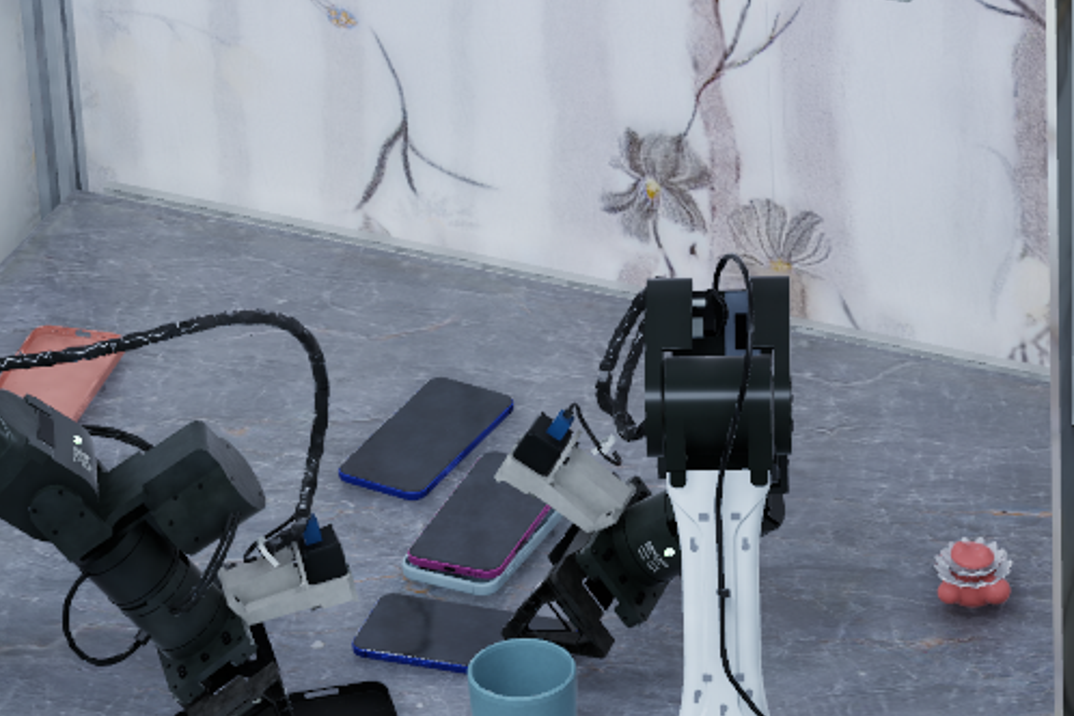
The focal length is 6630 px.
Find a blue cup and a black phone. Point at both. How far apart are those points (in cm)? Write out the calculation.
Blue cup: pixel (535, 682), depth ≈ 447.5 cm
Black phone: pixel (397, 471), depth ≈ 476.6 cm
Offset across the image ≈ 16.9 cm
Depth offset = 476.6 - 447.5 = 29.1 cm
Total distance = sqrt(offset across the image^2 + depth offset^2) = sqrt(16.9^2 + 29.1^2) = 33.7 cm
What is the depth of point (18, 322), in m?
4.994
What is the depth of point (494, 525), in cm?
467.8
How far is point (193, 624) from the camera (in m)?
4.413
